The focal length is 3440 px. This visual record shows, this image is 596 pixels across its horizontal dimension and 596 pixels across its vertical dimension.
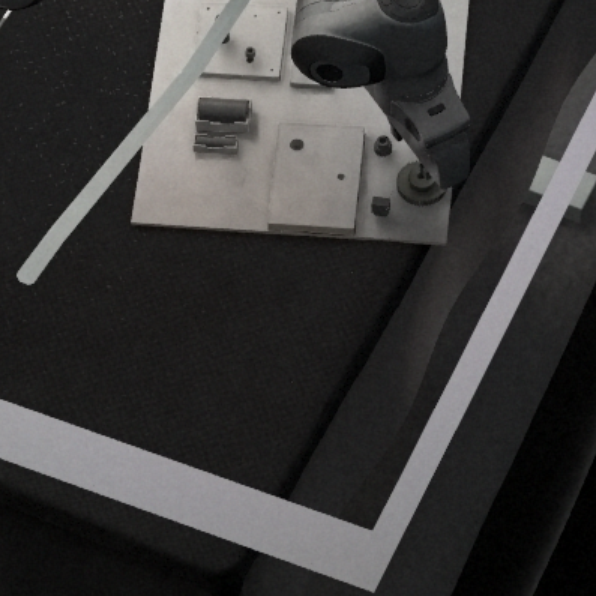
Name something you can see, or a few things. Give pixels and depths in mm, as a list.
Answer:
- large grey cylinder (209, 105): 4221 mm

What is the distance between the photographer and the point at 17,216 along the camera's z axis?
4189mm

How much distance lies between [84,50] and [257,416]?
1.918ft

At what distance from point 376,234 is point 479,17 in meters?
0.358

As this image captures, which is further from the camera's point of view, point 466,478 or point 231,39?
point 466,478

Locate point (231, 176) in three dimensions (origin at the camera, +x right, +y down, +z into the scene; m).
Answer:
(-0.081, -0.148, 4.202)

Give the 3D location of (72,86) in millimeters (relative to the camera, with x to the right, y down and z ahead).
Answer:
(-281, -264, 4294)

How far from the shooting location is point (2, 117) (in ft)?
14.009

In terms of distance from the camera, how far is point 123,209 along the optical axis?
13.745 feet

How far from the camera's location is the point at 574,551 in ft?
15.823

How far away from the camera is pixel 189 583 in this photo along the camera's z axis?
395.1 centimetres

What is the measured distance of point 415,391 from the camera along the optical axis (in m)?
4.339

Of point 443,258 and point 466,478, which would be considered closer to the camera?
point 443,258

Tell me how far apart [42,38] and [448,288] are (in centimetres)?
60.2

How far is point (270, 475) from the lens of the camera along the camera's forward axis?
13.053 ft

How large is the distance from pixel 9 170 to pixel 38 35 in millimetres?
209

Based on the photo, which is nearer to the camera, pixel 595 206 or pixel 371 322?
pixel 371 322

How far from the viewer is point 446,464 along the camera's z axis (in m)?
4.905
